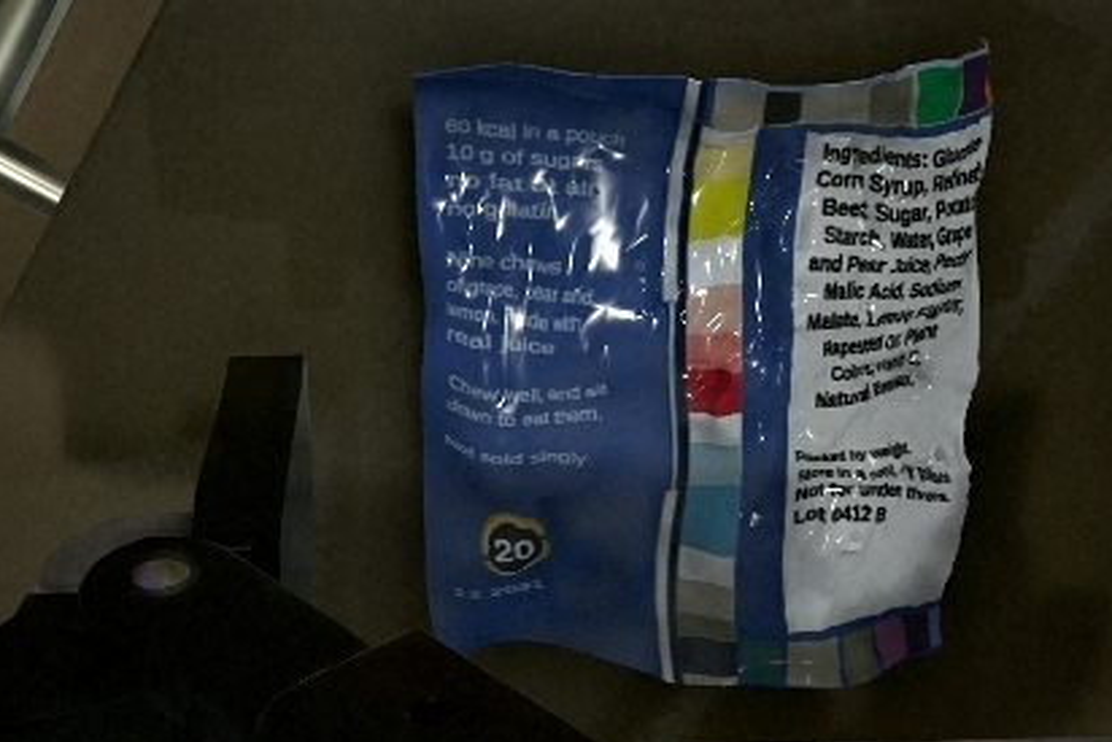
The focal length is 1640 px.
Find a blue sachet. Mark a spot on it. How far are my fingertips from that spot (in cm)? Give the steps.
Where the fingertips would meet: at (720, 373), depth ≈ 17.5 cm
Blue sachet: at (781, 257), depth ≈ 17.6 cm
Forward = object depth - fingertip depth = 17.6 - 17.5 = 0.1 cm
Right of the fingertips ≈ 0.7 cm
Down from the fingertips ≈ -1.2 cm
Total distance = sqrt(forward^2 + right^2 + down^2) = sqrt(0.1^2 + 0.7^2 + (-1.2)^2) = 1.4 cm
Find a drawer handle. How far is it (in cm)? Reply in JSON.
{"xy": [1, 66], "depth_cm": 28.8}
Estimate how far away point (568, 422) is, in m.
0.183
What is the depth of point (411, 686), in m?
0.096
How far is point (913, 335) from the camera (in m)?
0.184
